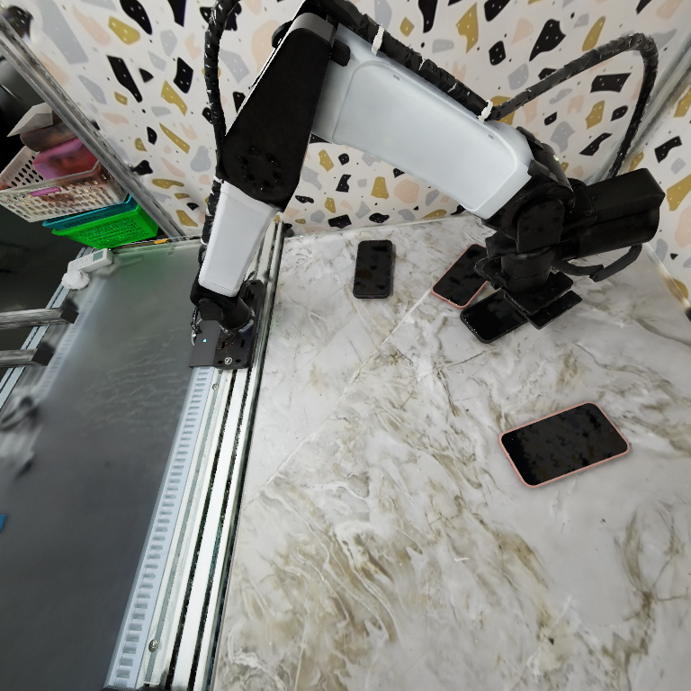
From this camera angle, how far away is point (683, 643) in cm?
28.6

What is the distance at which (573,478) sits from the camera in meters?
0.364

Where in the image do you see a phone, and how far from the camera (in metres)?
(526, 448), 0.379 metres

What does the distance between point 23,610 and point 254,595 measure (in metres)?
0.354

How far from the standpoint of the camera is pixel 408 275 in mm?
557

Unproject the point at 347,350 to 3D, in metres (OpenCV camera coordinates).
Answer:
(0.004, 0.009, 0.502)

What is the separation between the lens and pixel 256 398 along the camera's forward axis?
0.510m

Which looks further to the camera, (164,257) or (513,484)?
(164,257)

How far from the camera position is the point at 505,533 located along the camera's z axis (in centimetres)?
34.9

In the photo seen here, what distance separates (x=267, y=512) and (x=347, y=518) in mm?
121

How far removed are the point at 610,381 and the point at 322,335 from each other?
1.525 feet

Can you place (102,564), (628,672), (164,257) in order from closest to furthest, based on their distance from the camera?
(628,672)
(102,564)
(164,257)

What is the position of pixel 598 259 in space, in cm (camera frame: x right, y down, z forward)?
(47.2, -16.0, 50.7)

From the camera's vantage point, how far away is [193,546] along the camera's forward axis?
1.310 feet

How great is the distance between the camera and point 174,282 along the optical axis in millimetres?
662

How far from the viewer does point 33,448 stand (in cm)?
51.5

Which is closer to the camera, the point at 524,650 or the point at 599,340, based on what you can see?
the point at 524,650

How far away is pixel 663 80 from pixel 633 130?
0.986ft
